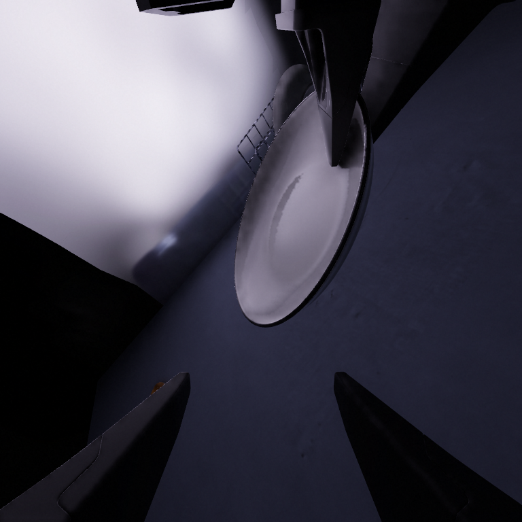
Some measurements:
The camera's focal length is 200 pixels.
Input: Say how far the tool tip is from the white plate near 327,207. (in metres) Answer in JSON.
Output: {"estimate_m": 0.114}
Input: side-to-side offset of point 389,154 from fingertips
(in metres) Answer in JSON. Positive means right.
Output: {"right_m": 0.222}
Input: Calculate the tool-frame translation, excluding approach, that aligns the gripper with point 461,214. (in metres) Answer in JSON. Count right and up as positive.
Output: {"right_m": 0.231, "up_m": 0.082}
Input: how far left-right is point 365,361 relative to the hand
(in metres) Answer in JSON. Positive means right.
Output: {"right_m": 0.110}
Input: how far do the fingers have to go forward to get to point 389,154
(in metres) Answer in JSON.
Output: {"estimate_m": 0.292}
